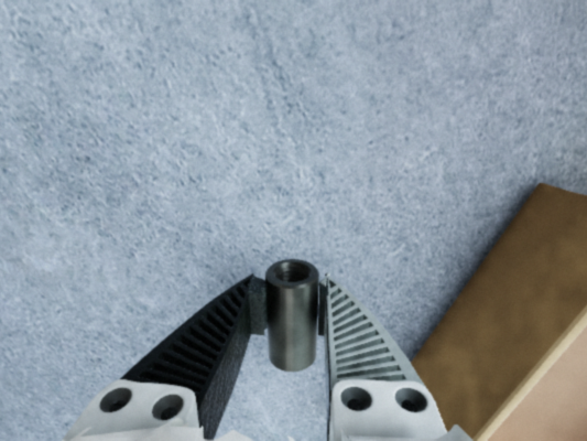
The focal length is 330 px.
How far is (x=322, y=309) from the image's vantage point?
0.355 ft

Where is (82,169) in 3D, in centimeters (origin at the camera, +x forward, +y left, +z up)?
(13.3, 8.3, 2.0)

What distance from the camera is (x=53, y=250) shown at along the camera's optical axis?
5.65 inches

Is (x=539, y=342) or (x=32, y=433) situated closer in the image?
(x=539, y=342)

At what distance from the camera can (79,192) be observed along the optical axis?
13.6 centimetres

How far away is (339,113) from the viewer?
0.131m

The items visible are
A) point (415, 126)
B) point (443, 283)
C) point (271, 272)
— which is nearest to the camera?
point (271, 272)

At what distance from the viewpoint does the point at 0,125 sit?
126 mm

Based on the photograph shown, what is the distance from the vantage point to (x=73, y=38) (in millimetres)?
118

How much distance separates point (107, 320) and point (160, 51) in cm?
11.9

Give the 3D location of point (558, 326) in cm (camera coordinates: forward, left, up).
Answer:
(11.1, -8.9, -3.6)

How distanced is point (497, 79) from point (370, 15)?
0.184 feet

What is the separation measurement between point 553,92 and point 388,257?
0.094m

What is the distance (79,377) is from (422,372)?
0.548 ft

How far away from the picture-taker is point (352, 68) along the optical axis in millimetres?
126

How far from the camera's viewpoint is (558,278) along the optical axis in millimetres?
117

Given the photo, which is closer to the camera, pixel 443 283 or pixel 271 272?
pixel 271 272

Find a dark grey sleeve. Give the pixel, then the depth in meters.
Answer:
(284, 319), 0.108 meters
